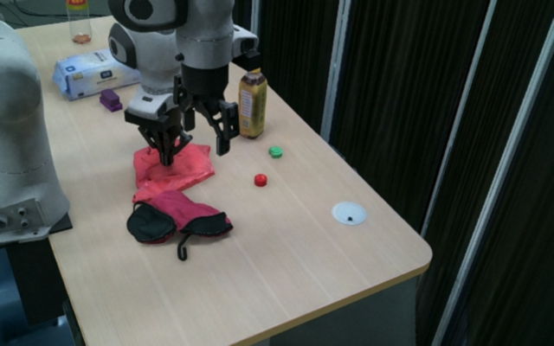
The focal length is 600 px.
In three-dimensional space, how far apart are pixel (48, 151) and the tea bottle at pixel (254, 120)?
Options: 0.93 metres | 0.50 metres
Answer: 0.50 metres
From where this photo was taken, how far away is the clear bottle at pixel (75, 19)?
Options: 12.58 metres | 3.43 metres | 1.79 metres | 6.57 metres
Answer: 1.79 metres
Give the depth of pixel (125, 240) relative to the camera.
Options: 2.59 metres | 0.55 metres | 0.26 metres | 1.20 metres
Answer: 1.20 metres
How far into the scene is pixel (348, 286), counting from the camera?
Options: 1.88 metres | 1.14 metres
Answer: 1.14 metres
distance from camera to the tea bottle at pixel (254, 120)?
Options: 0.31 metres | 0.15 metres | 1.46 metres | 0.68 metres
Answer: 1.46 metres
